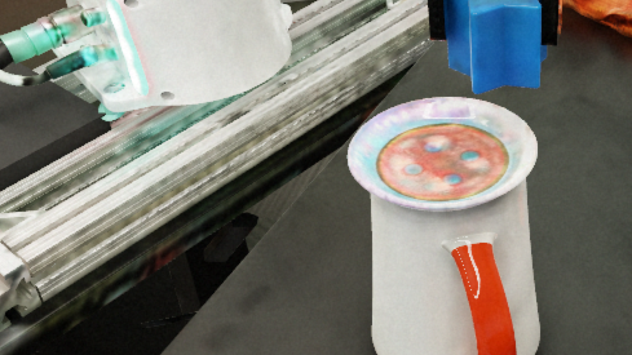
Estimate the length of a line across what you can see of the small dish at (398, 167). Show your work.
True size: about 8.7 cm
Edges: (347, 154), (537, 154)
Apparent size = 537 - 347 = 190 px
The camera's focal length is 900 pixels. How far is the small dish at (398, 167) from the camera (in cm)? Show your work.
Distance from the camera = focal length * true size / apparent size = 900 * 8.7 / 190 = 41.2 cm
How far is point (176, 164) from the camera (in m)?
0.651
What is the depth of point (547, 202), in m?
0.570
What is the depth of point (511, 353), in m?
0.386
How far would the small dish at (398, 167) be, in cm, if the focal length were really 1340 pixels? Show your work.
Distance from the camera = focal length * true size / apparent size = 1340 * 8.7 / 190 = 61.4 cm
